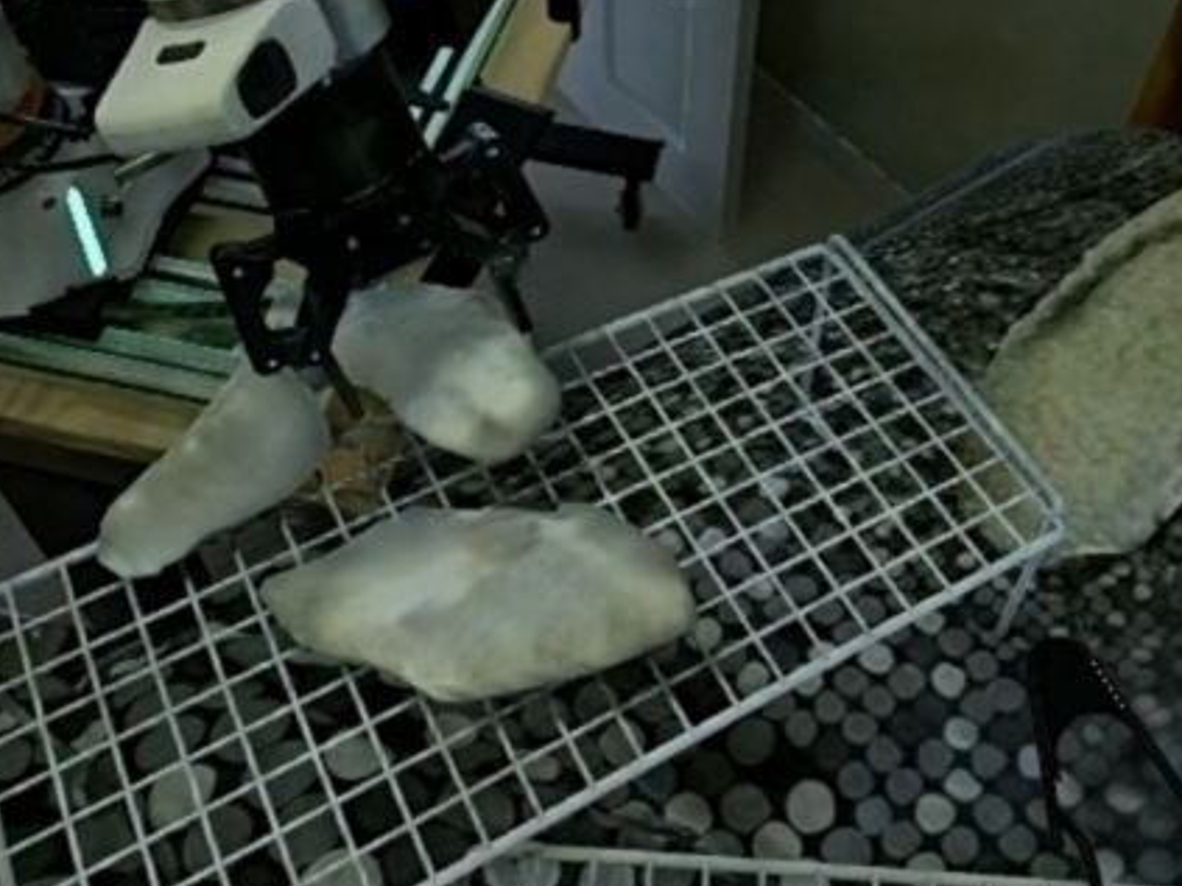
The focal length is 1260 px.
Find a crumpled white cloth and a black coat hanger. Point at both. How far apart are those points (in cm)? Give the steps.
Crumpled white cloth: pixel (437, 616), depth ≈ 60.3 cm
Black coat hanger: pixel (1052, 702), depth ≈ 64.7 cm
Offset across the image ≈ 31.3 cm
Depth offset = 64.7 - 60.3 = 4.4 cm
Distance = √(offset across the image² + depth offset²) = √(31.3² + 4.4²) = 31.6 cm
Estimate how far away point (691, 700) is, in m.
0.80
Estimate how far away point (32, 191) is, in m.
0.88
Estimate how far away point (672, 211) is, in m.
2.19
